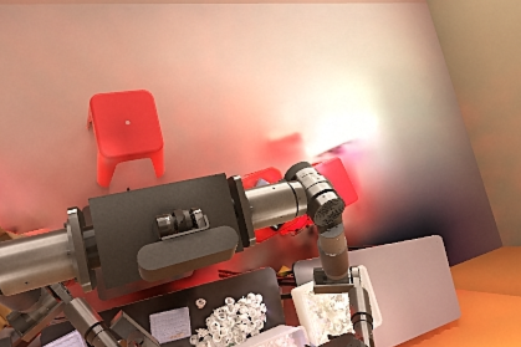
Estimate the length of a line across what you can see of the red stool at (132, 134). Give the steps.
Actual size ≈ 27.7 cm
Opposite edges: (95, 141), (161, 129)
Apparent size = sqrt((161 - 95)^2 + (141 - 129)^2) = 67 px
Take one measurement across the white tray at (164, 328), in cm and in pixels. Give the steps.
Actual size ≈ 13.1 cm
Opposite edges: (150, 330), (190, 321)
Apparent size = sqrt((190 - 150)^2 + (330 - 321)^2) = 41 px
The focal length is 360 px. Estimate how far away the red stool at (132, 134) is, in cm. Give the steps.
Depth = focal length * actual size / apparent size = 360 * 27.7 / 67 = 148.8 cm
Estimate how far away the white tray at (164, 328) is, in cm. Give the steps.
Depth = focal length * actual size / apparent size = 360 * 13.1 / 41 = 115.0 cm
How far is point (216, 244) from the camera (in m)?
0.560
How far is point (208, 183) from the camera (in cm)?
74.6
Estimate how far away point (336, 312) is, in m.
1.323
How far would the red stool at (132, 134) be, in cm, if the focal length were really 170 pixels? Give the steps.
Depth = focal length * actual size / apparent size = 170 * 27.7 / 67 = 70.3 cm
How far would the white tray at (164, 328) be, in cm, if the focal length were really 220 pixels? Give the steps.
Depth = focal length * actual size / apparent size = 220 * 13.1 / 41 = 70.3 cm
